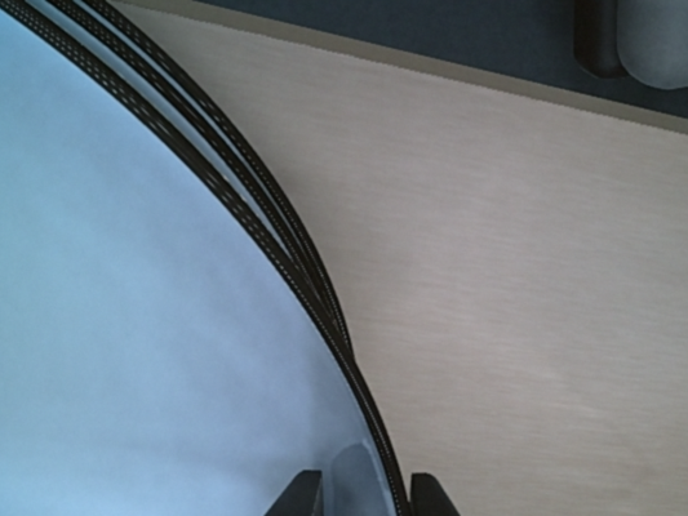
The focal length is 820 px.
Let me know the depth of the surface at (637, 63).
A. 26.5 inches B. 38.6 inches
A
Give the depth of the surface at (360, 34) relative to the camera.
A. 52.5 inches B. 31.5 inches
B
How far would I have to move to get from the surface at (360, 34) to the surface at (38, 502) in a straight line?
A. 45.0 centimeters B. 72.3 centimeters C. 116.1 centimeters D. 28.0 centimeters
B
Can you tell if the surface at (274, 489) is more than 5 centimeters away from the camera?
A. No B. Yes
B
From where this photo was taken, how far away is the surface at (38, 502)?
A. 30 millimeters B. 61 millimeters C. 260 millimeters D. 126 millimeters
D
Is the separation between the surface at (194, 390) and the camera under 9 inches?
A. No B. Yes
B
